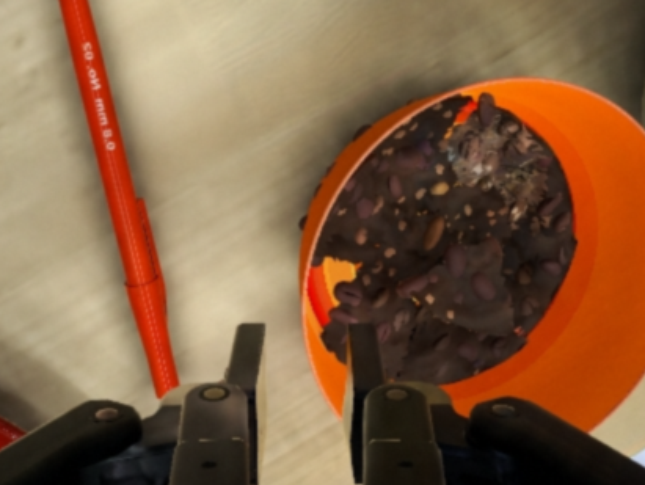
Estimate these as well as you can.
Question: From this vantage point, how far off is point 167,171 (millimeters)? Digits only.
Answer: 270

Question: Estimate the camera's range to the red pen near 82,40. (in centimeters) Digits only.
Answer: 24.5

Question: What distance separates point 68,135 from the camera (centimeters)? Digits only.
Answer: 25.9

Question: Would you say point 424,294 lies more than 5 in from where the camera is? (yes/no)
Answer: yes

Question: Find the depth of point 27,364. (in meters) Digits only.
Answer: 0.275

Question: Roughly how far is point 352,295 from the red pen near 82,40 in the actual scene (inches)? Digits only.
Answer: 4.3

